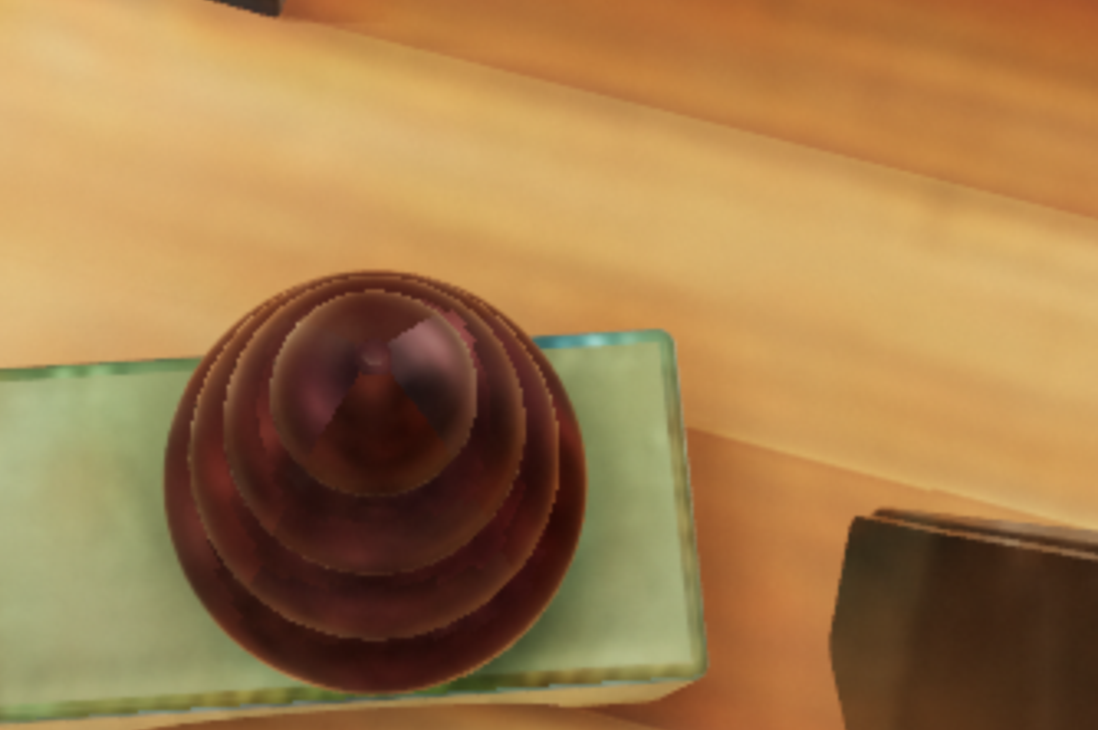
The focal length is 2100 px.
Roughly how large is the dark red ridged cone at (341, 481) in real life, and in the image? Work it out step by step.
True span ≈ 3.4 cm
Endpoints: (161, 481), (588, 481)
Span in the image = 588 − 161 = 427 px
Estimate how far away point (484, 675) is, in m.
0.17
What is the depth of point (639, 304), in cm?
21.1
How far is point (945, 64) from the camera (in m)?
0.22
